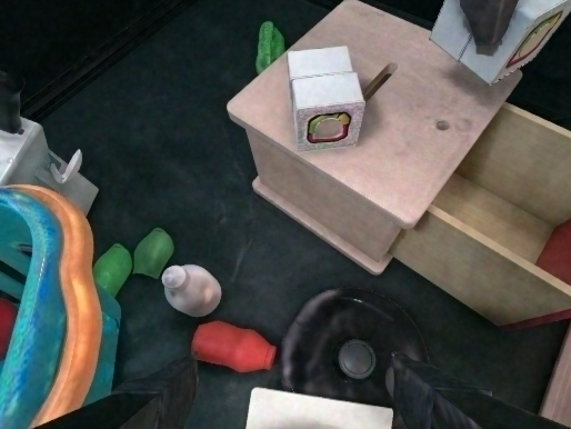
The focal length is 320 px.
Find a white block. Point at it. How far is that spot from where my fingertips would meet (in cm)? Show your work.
Where the fingertips would meet: pixel (291, 364), depth ≈ 10.7 cm
White block: pixel (329, 100), depth ≈ 16.6 cm
Forward = object depth − fingertip depth = 16.6 − 10.7 = 5.9 cm
Right of the fingertips ≈ 1.9 cm
Down from the fingertips ≈ -11.3 cm
Distance = √(forward² + right² + down²) = √(5.9² + 1.9² + (-11.3)²) = 12.9 cm
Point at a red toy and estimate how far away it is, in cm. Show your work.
Position in the image: (233, 345)
Edges: (194, 336), (273, 358)
Apparent size = √((273 − 194)² + (358 − 336)²) = 82 px
Real size ≈ 6.1 cm
Distance = focal length × real size ÷ apparent size = 320 × 6.1 ÷ 82 = 23.8 cm
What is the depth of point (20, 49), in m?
0.339
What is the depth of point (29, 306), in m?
0.147
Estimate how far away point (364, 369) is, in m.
0.221
